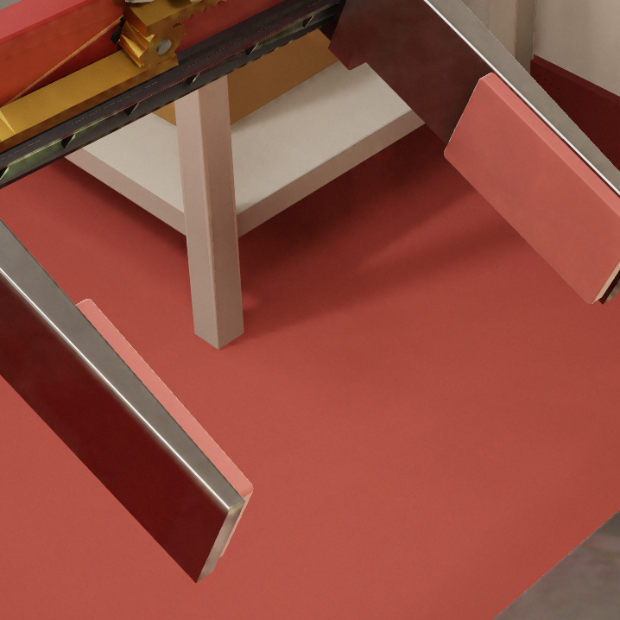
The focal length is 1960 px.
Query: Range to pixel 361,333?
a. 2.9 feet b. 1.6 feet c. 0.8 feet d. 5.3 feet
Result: d.
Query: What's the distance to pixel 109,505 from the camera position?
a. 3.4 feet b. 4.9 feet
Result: b.
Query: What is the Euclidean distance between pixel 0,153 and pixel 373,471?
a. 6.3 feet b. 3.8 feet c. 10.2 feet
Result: b.
